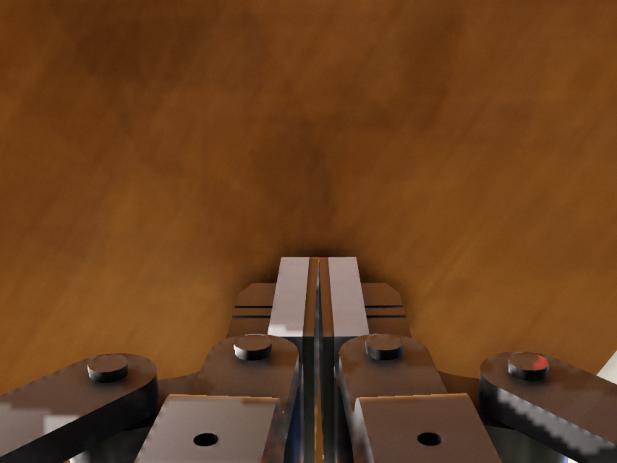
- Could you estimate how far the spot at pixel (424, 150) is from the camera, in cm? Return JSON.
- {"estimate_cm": 15.6}
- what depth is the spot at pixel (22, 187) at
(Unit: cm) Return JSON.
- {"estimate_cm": 16.6}
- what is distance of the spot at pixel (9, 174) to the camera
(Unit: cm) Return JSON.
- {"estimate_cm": 16.5}
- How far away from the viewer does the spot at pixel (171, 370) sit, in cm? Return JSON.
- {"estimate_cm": 17.1}
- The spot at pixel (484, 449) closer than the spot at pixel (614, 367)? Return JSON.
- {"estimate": true}
